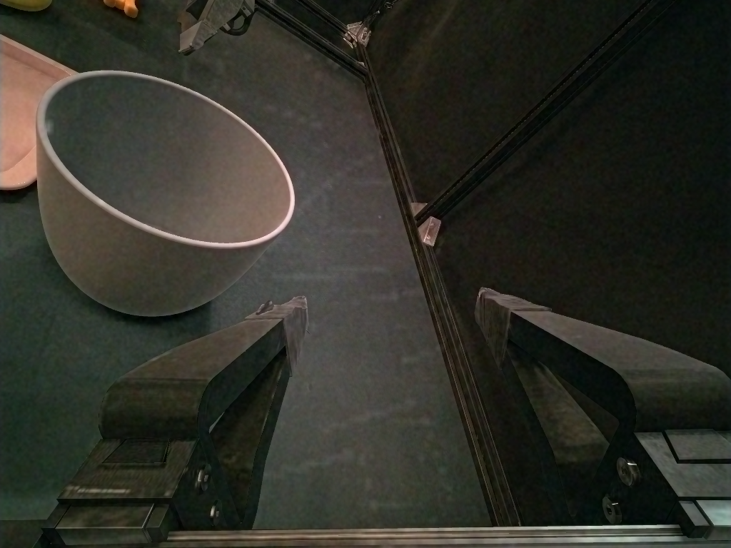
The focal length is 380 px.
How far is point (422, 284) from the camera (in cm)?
47.4
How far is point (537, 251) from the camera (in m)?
0.405
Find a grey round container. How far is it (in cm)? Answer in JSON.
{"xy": [116, 211], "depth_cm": 15.6}
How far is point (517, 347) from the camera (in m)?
0.126
